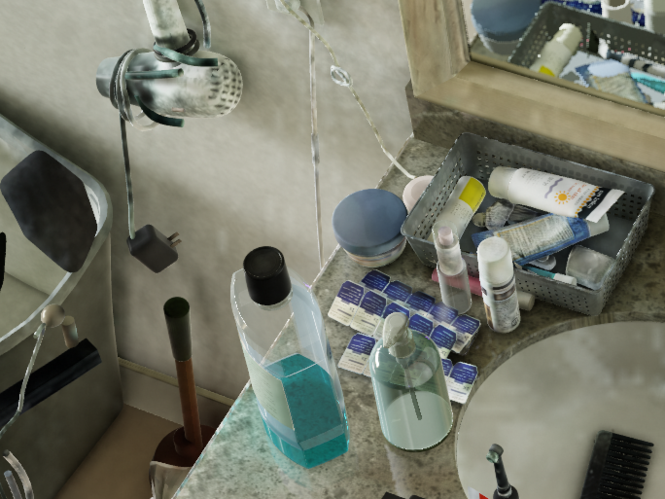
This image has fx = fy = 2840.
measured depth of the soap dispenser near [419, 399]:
2.8 meters
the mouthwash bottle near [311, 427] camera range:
2.8 meters
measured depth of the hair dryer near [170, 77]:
3.2 meters
